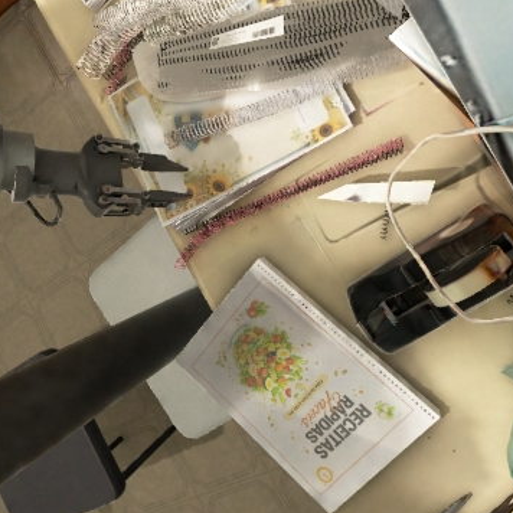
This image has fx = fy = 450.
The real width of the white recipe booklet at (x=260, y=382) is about 30 cm.
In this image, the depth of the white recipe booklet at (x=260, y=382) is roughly 62 cm.
